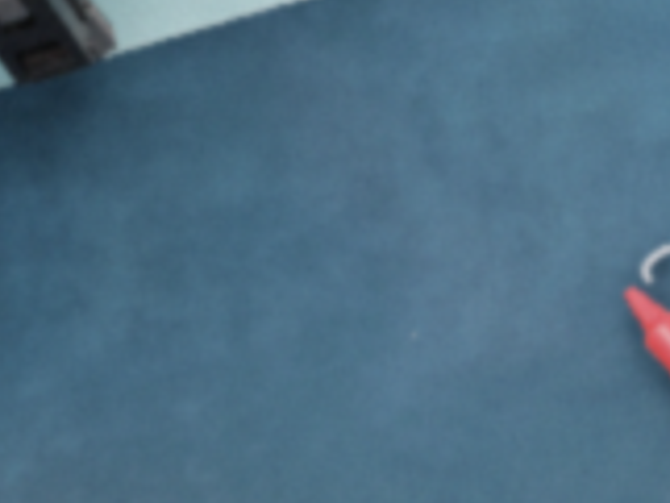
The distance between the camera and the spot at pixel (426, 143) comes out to 106.4 cm.
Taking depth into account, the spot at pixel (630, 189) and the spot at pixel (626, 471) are 9.3 cm apart.
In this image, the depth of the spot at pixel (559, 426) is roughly 102.7 cm.
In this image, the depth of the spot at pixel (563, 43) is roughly 106.3 cm.
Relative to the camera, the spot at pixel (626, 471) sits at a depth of 101.8 cm.
